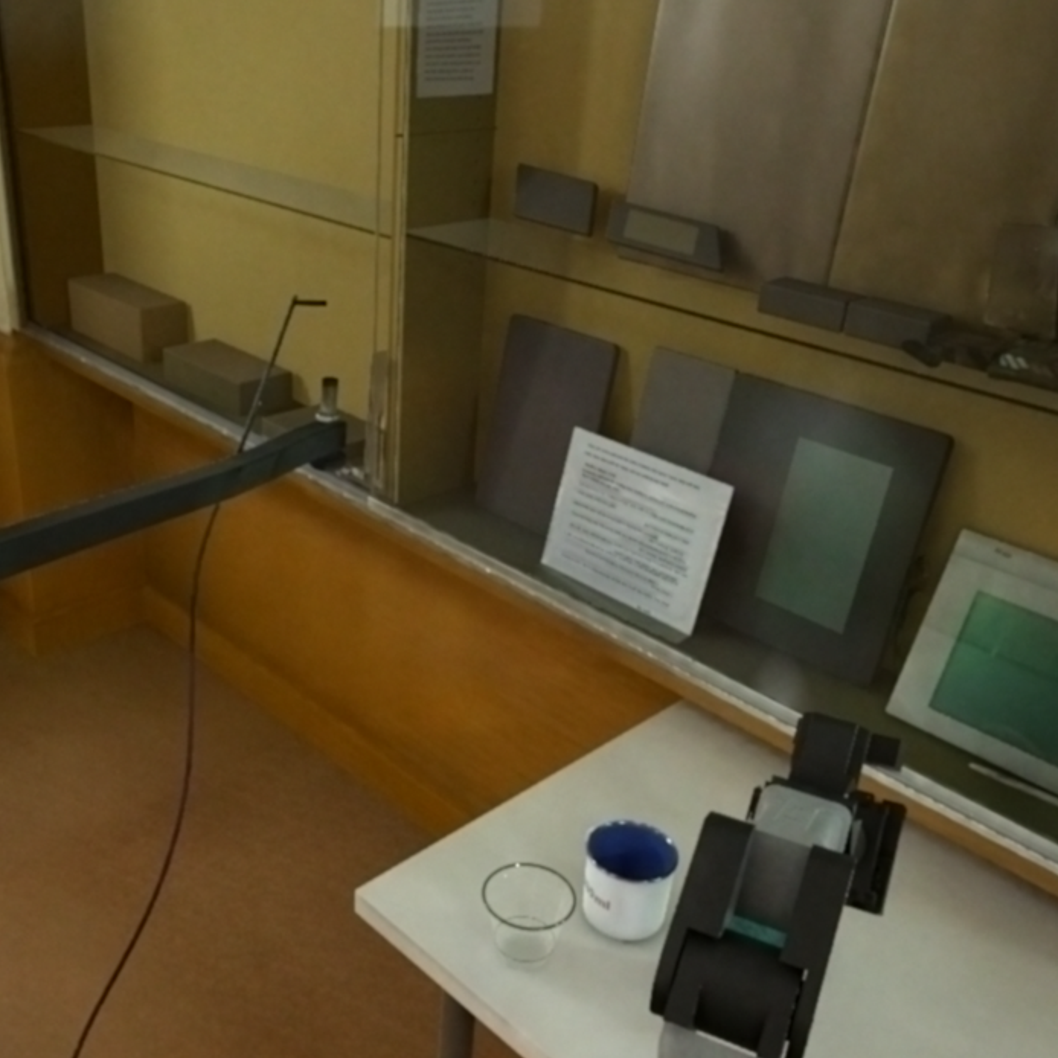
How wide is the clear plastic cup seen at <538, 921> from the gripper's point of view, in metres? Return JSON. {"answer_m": 0.09}
